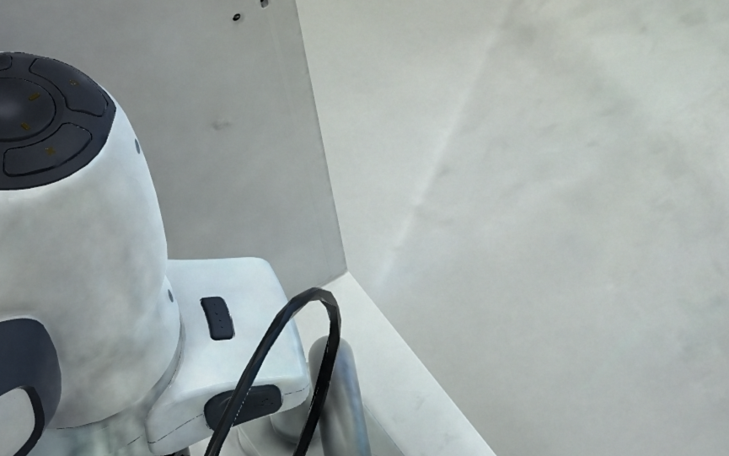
point (8, 152) distance to camera - 773 mm
larger camera distance point (449, 409) or point (329, 381) - Point (449, 409)
camera range to point (206, 83) - 1048 mm
point (67, 104) z distance from camera - 792 mm
point (320, 452) depth from viewpoint - 1120 mm
camera-to-point (320, 139) distance - 1120 mm
point (449, 409) distance from point (206, 83) - 213 mm
